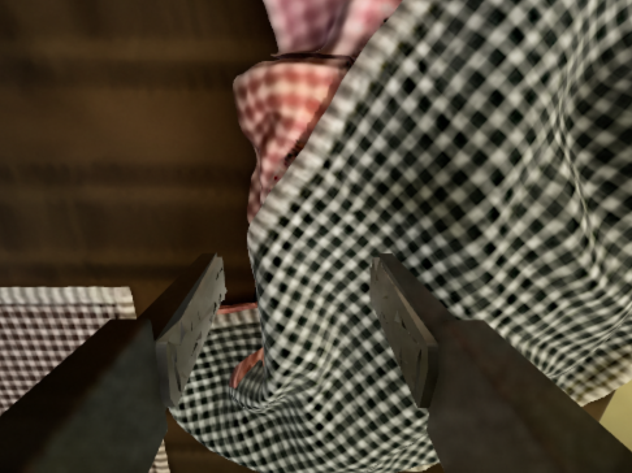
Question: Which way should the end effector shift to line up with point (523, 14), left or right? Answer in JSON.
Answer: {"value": "right"}

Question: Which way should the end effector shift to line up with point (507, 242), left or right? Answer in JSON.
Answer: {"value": "right"}

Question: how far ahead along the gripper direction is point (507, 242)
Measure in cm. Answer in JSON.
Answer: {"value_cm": 2.7}

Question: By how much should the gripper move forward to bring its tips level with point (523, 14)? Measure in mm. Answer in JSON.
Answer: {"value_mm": 33}

